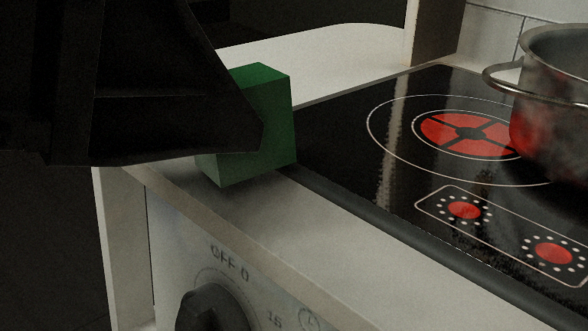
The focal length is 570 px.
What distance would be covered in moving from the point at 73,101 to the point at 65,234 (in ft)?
3.437

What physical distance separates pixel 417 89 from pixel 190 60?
18.8 cm

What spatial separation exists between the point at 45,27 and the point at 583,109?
0.197 metres

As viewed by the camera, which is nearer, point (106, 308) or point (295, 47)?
point (295, 47)

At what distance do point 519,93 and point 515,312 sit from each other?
0.303 feet

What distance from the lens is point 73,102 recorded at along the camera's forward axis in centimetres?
16.4

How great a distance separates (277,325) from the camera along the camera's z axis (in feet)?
0.769

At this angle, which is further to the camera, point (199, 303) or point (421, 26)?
point (421, 26)

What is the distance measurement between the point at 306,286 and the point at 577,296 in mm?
89

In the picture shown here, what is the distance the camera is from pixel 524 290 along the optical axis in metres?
0.188

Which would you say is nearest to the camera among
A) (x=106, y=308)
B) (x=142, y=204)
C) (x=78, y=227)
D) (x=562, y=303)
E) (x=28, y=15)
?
(x=28, y=15)

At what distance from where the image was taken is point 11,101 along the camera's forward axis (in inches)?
6.19

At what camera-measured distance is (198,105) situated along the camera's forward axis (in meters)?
0.207

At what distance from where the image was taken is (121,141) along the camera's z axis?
195mm

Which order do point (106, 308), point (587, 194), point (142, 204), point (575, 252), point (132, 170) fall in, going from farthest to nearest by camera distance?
point (106, 308), point (142, 204), point (132, 170), point (587, 194), point (575, 252)

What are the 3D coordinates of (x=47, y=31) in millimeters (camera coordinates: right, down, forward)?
(-79, -43, 183)

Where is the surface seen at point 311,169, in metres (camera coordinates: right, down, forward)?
(0.008, 0.002, 0.253)

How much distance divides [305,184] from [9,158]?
4.353ft

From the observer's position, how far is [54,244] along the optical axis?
43.24 inches

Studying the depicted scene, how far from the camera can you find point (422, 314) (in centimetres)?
18.0

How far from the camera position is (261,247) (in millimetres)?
208

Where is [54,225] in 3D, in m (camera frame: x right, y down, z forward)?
(-0.481, 0.121, 1.151)
